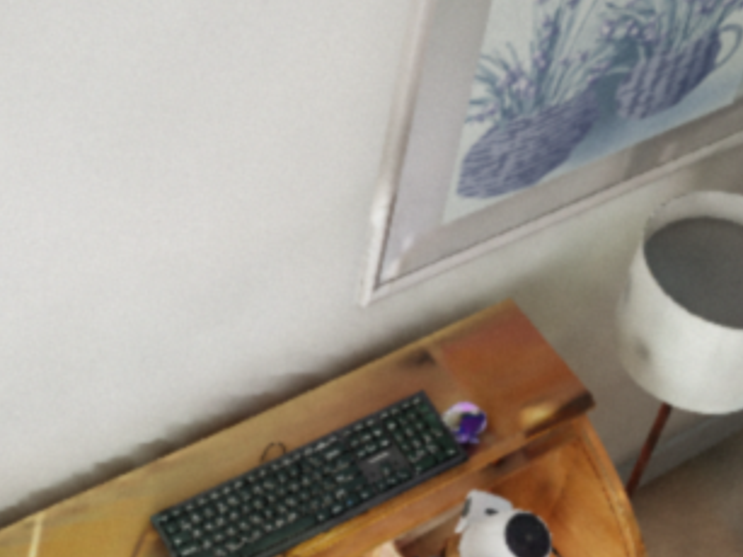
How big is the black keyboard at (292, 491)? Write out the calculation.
True size ≈ 44.4 cm
Edges: (169, 554), (442, 417)
Size in the image = √((442 - 169)² + (554 - 417)²) = 305 px
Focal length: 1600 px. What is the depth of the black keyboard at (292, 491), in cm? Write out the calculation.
Distance from the camera = focal length × true size / size in the image = 1600 × 44.4 / 305 = 232.9 cm
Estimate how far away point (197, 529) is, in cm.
218.4
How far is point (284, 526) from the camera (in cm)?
221.8
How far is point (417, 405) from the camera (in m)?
2.38
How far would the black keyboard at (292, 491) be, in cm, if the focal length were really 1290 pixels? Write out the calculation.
Distance from the camera = focal length × true size / size in the image = 1290 × 44.4 / 305 = 187.8 cm
